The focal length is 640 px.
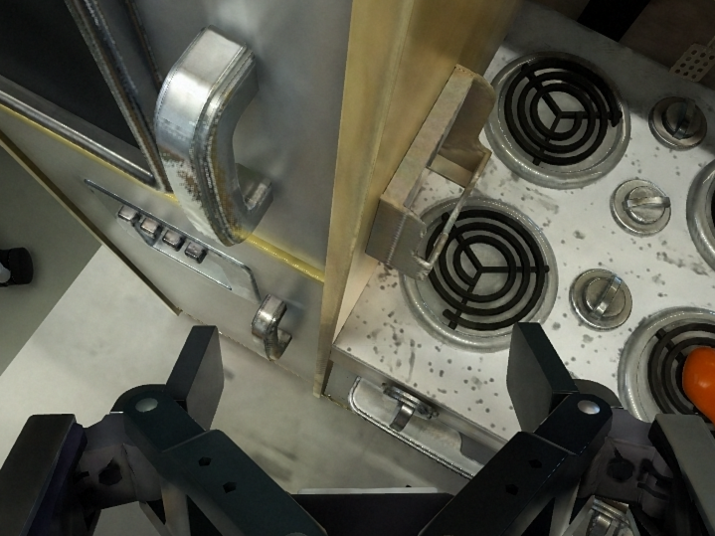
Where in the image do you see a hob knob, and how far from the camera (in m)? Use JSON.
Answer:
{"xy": [679, 114], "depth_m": 0.584}

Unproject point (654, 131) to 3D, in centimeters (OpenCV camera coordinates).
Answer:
(27.1, -12.4, 58.6)

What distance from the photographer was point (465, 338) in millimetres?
512

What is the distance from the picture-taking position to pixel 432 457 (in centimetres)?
62.7

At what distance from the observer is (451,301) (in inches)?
20.24

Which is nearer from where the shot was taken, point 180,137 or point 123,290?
point 180,137

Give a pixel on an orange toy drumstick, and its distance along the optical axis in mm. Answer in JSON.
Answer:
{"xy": [713, 370], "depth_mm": 486}

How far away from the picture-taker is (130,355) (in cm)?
104.9

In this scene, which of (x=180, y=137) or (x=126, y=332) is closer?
(x=180, y=137)

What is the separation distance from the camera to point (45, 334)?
3.436 ft

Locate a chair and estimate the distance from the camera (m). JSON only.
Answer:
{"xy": [10, 261], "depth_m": 1.013}

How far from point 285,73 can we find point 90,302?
98.8 cm

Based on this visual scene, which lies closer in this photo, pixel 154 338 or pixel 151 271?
pixel 151 271

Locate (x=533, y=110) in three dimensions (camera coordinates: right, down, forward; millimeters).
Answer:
(155, -138, 567)

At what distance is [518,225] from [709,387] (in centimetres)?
18.9

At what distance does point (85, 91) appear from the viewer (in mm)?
272

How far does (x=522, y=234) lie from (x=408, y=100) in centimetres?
37.3

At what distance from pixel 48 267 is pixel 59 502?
3.478ft

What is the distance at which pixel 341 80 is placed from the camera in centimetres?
17.1

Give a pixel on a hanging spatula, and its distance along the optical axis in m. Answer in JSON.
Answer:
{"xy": [701, 47], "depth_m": 0.497}

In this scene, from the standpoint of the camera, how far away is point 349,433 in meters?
1.04
